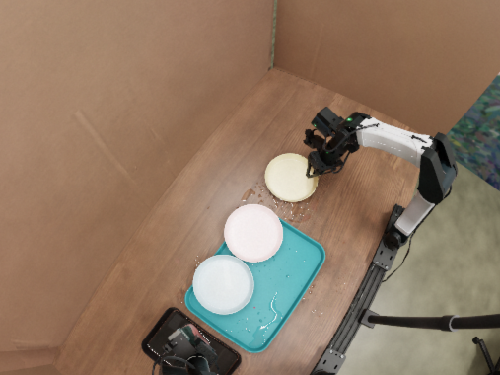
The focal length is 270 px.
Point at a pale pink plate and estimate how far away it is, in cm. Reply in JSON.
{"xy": [250, 238], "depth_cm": 85.0}
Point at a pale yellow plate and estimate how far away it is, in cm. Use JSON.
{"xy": [286, 174], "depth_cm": 95.8}
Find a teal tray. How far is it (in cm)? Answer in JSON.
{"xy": [287, 279], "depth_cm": 81.0}
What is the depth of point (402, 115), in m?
1.038
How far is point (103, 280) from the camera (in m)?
0.793
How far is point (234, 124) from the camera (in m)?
1.054
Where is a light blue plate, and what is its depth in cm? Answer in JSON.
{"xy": [235, 285], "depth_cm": 79.2}
